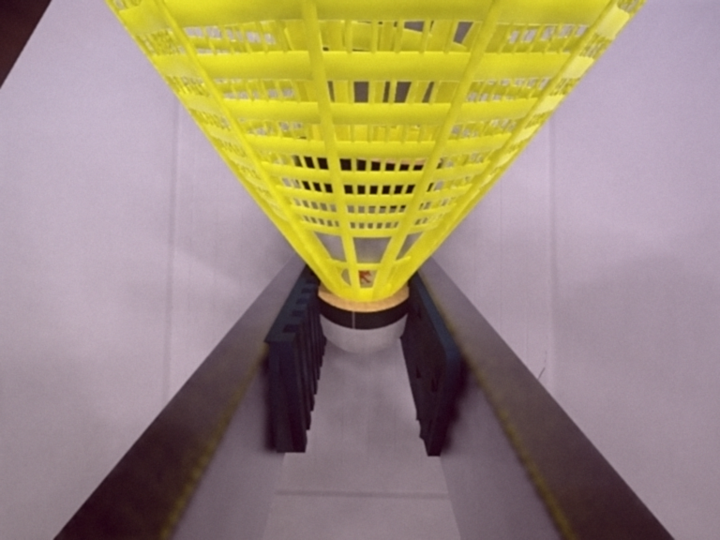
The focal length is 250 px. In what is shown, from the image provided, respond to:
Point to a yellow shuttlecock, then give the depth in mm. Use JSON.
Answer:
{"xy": [375, 318], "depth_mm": 53}

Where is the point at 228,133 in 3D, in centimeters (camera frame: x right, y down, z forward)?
(-1.3, -1.4, 2.5)

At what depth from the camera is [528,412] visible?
25 millimetres

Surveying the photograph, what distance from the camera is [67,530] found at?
0.017 meters

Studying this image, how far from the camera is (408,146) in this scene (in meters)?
0.022

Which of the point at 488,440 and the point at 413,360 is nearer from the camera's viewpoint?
the point at 488,440

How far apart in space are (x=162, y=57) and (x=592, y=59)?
4.1 cm

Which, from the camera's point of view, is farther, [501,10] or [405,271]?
[405,271]

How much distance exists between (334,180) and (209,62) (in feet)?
0.042

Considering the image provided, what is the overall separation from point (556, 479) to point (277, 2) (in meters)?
0.038

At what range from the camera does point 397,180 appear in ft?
0.083

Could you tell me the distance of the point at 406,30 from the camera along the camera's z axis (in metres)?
0.026

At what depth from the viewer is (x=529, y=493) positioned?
20 millimetres

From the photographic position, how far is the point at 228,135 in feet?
0.085

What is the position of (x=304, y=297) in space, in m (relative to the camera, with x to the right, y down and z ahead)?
(-0.010, 0.005, 0.046)

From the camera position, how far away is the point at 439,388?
3.7cm
